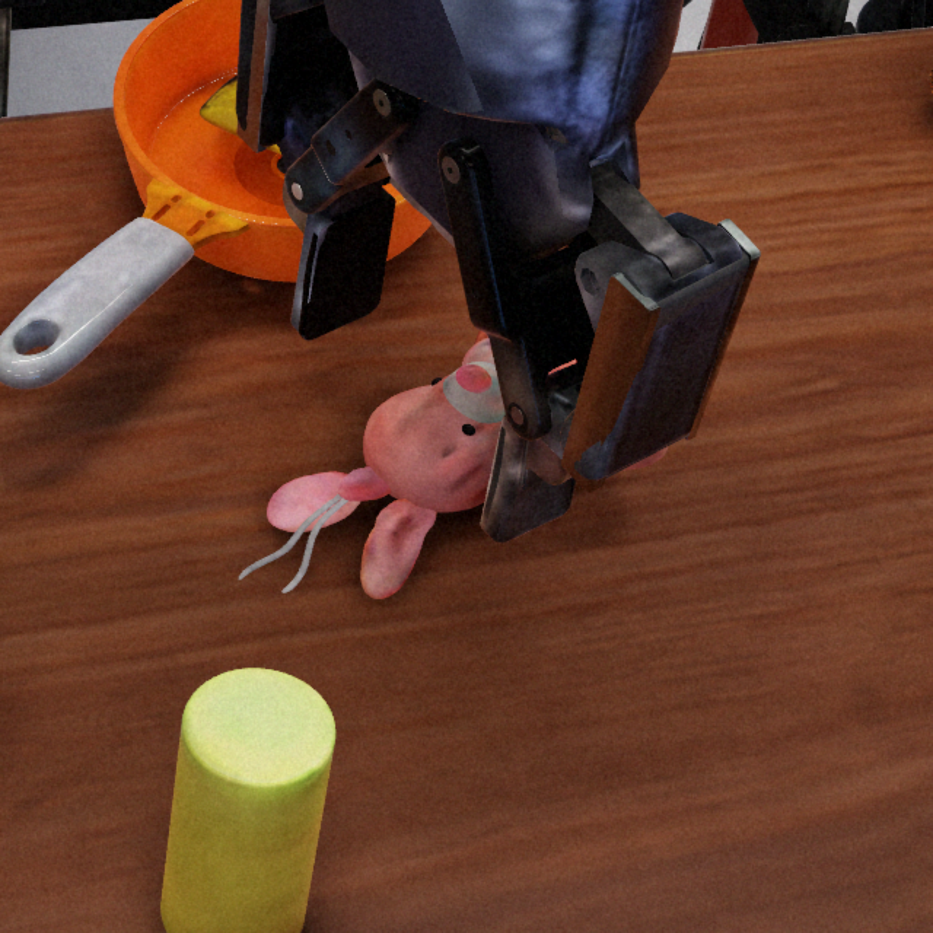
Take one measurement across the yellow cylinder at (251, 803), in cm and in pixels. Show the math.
True size ≈ 2.9 cm
Edges: (173, 795), (322, 812)
Apparent size = √((322 - 173)² + (812 - 795)²) = 150 px
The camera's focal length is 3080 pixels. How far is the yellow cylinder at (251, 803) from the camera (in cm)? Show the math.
Depth = focal length · true size / apparent size = 3080 · 2.9 / 150 = 59.5 cm
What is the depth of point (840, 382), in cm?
77.0
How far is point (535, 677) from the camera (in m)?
0.688
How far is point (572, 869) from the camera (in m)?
0.652
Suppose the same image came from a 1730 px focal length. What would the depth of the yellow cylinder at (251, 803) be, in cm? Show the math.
Depth = focal length · true size / apparent size = 1730 · 2.9 / 150 = 33.4 cm
